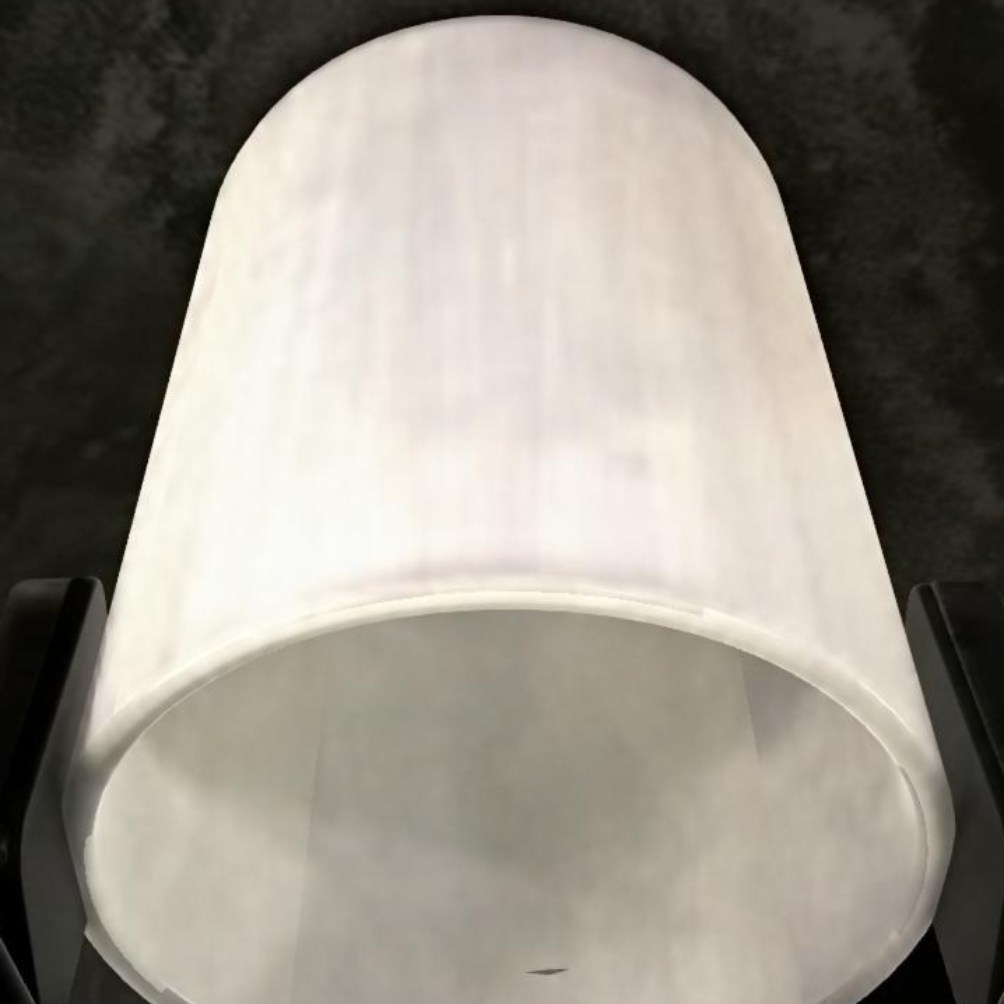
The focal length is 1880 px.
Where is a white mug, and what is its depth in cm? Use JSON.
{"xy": [406, 740], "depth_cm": 19.9}
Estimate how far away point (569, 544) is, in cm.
13.0
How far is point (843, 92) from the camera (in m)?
0.198
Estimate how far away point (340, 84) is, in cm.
18.5
